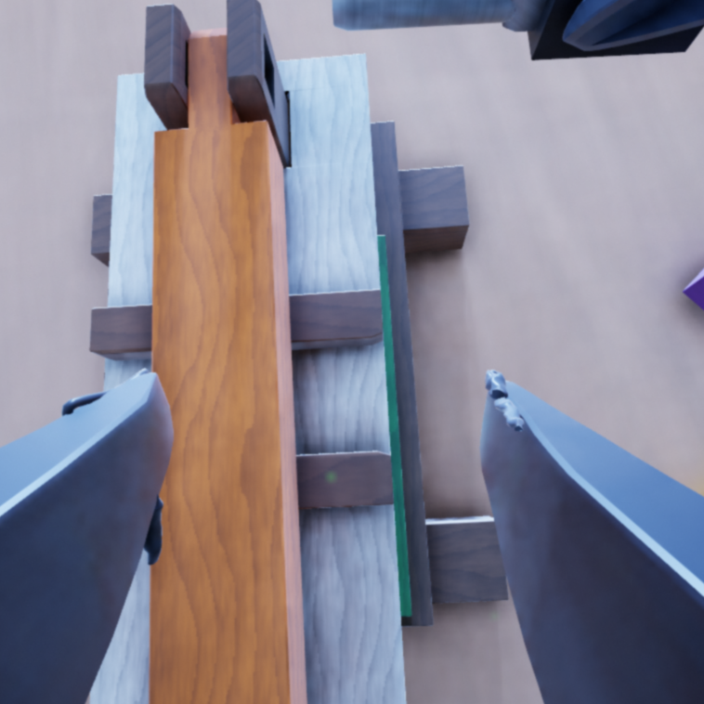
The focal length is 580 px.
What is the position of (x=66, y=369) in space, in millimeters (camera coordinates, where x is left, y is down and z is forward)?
(114, 7, 230)

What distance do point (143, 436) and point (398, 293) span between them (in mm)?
125

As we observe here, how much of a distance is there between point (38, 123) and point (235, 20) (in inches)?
6.85

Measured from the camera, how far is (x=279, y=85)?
0.151 metres

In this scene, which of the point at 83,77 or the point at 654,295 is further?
the point at 83,77

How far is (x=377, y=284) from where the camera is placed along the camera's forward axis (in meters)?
0.148

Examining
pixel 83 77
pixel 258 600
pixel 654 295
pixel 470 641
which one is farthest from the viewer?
pixel 83 77

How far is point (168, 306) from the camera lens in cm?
12.0

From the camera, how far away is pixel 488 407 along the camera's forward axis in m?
0.076

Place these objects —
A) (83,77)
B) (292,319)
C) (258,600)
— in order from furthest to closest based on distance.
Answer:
(83,77) > (292,319) > (258,600)

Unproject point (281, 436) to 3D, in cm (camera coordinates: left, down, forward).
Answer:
(1.4, 1.7, 11.6)

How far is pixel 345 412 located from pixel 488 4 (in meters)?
0.094

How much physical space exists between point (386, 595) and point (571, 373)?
0.122m

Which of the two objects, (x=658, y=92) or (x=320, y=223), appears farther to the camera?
(x=658, y=92)

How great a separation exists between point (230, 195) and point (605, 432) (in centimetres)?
16.0

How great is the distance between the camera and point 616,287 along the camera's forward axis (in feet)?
0.730

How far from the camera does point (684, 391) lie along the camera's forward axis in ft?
0.697

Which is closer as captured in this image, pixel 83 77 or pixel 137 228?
pixel 137 228

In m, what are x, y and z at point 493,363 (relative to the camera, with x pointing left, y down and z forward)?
(-0.054, 0.004, 0.219)

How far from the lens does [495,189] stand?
23.4 centimetres

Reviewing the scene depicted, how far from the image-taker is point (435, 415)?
0.710 ft

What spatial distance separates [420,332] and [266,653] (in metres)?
0.140

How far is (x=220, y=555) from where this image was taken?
10.9 centimetres
